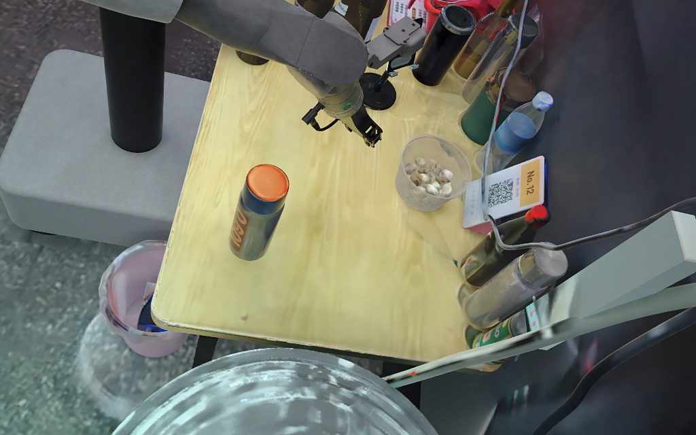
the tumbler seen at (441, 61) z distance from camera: 122.6 cm
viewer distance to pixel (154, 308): 89.0 cm
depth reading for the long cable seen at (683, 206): 53.6 cm
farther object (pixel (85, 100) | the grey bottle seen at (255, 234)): Pixel (85, 100)
